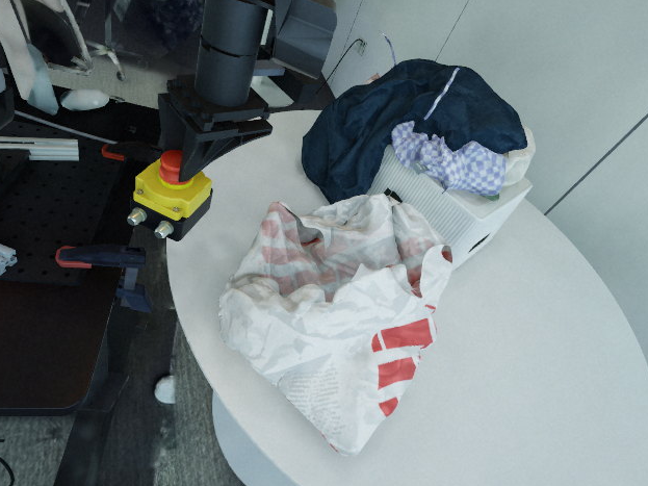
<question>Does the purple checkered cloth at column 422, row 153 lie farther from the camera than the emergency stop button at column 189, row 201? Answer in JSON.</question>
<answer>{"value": true}</answer>
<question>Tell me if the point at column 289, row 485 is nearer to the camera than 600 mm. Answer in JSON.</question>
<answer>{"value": false}</answer>
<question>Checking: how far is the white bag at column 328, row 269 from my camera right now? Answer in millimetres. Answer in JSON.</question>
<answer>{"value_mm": 600}</answer>
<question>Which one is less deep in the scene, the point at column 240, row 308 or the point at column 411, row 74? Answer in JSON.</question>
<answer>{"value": "point at column 240, row 308"}</answer>
